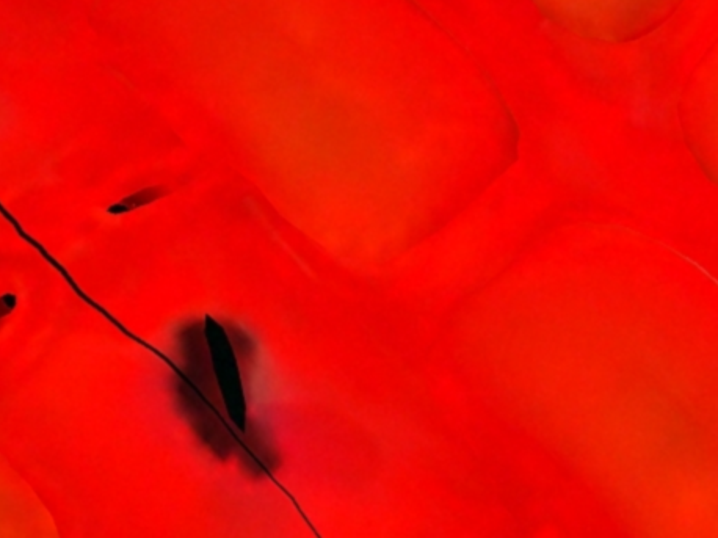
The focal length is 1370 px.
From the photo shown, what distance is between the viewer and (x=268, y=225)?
15.0 centimetres

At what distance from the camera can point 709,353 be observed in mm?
142

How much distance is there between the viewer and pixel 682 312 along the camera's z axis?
146 millimetres

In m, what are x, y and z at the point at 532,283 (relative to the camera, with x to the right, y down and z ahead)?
(0.019, 0.002, 0.148)

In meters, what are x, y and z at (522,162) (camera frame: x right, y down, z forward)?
(0.019, -0.012, 0.159)

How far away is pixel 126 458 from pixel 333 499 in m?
0.022

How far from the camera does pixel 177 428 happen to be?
14.1 centimetres

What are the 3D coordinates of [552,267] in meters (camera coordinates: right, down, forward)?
(0.021, 0.000, 0.150)

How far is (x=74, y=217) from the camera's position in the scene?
0.490 ft

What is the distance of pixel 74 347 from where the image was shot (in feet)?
0.476

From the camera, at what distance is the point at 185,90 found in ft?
0.508

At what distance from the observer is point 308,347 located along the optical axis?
14.6cm

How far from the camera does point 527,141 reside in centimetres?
16.0

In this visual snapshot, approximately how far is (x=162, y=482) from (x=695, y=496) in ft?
0.175

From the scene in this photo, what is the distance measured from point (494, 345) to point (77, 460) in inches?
1.74
